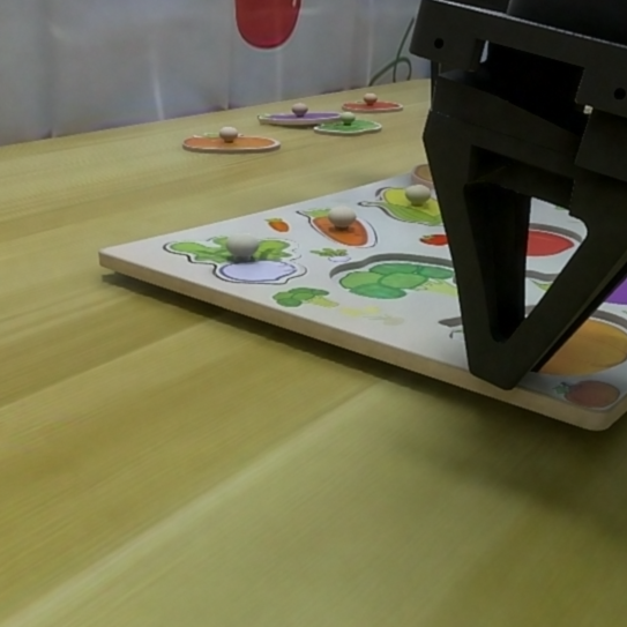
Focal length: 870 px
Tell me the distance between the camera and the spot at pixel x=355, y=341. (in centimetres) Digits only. 29.2
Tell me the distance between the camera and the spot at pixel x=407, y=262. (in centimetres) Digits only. 38.5
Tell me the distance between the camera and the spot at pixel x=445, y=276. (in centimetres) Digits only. 36.8
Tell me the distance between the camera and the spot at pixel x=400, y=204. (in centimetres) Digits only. 46.9
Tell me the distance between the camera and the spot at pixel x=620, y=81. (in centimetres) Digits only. 18.1
